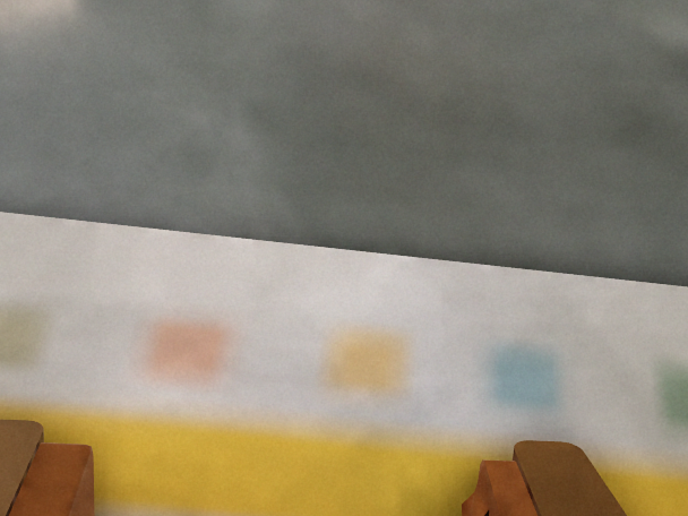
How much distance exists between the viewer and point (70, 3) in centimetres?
11.6

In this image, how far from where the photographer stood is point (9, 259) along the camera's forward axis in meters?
0.087

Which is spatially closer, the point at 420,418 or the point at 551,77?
the point at 420,418

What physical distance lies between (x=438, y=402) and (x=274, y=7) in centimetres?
5.7

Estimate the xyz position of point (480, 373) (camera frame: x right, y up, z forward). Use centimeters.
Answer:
(1.1, -1.0, 8.4)

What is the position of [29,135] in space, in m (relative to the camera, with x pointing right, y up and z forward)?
(-0.032, 0.012, 0.102)

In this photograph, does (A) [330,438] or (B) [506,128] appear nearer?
(A) [330,438]

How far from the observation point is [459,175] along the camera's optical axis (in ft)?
0.338

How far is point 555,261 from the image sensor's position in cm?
9.7

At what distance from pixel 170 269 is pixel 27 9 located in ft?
0.146

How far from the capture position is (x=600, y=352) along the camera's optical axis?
0.086 metres

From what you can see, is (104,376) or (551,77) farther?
(551,77)

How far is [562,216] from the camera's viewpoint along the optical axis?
0.330 feet

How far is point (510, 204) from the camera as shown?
0.332 ft

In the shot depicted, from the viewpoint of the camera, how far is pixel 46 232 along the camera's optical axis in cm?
9.0

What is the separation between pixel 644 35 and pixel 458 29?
0.072 ft

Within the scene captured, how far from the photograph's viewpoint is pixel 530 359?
85 millimetres

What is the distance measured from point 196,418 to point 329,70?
4.8 cm

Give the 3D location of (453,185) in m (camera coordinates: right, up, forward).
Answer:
(0.011, 0.007, 0.102)

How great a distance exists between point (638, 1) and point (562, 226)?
41 mm
